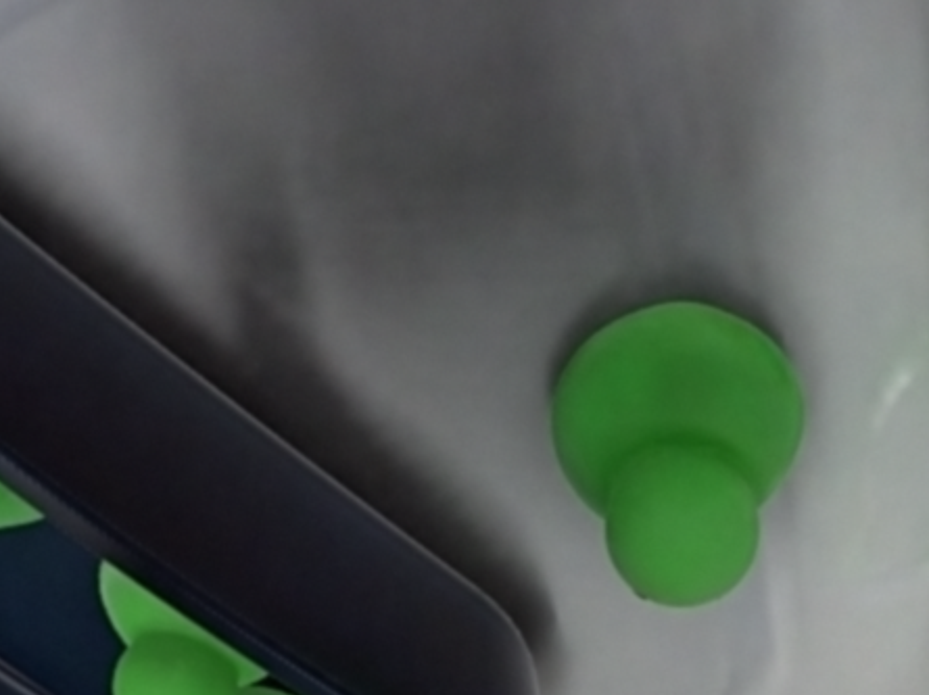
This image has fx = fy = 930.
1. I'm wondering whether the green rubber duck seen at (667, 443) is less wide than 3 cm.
no
